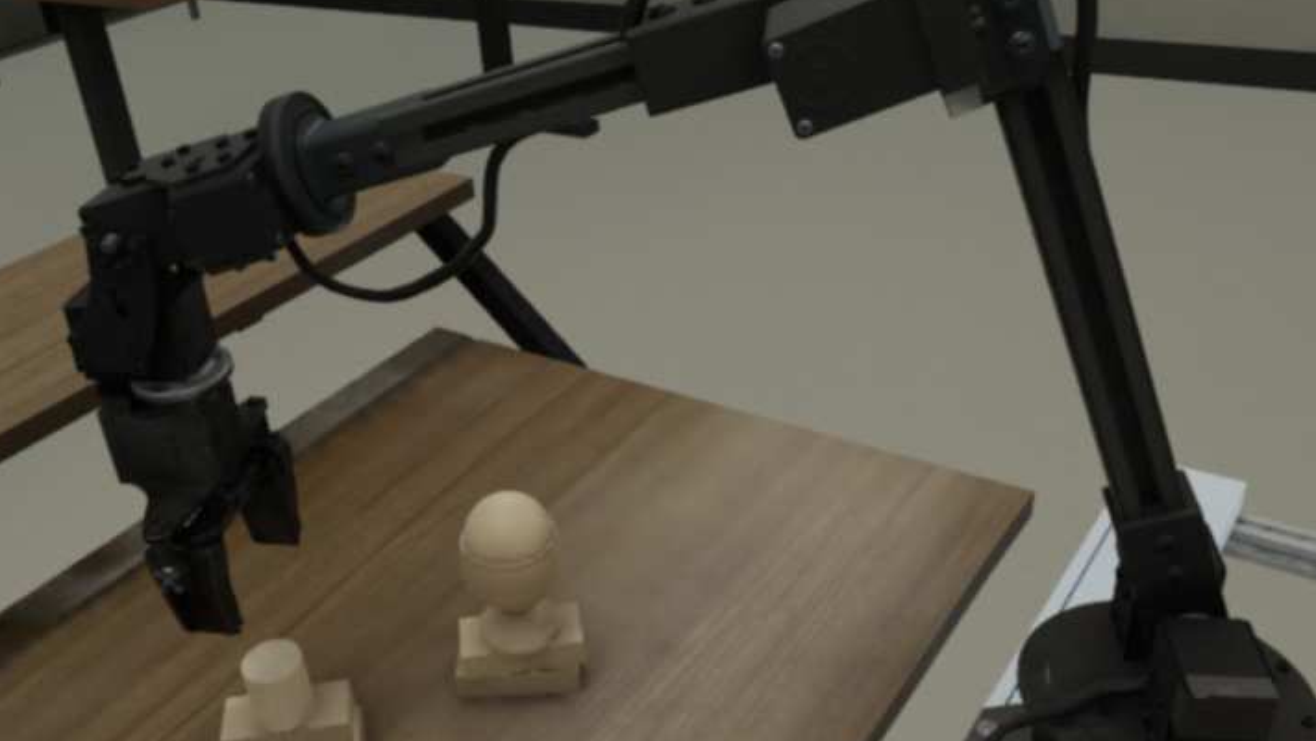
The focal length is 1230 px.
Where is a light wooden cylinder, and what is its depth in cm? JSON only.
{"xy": [271, 673], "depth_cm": 55.4}
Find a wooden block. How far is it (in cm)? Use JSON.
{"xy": [561, 656], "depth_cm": 60.1}
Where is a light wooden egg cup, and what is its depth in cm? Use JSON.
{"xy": [515, 632], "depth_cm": 59.4}
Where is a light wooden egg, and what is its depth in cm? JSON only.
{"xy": [522, 534], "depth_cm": 56.1}
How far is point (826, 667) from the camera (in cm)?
60.5
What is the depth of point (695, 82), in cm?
36.6
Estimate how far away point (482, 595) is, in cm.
57.5
